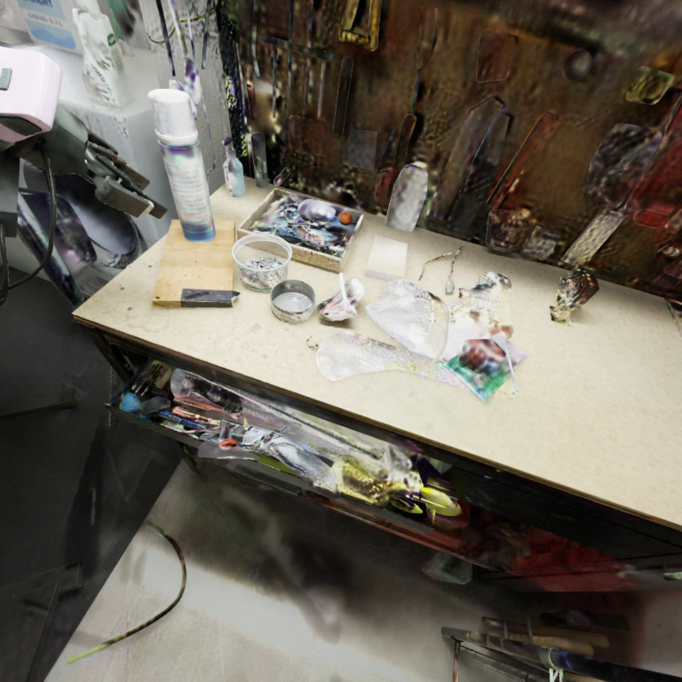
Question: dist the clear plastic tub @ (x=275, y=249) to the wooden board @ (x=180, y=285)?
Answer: About 203 mm

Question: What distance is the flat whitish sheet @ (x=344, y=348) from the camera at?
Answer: About 595 mm

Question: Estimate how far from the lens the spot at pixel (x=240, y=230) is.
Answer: About 714 mm

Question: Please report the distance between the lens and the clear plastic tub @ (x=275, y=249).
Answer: About 694 mm

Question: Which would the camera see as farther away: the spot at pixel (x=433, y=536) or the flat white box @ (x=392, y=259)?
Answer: The spot at pixel (x=433, y=536)

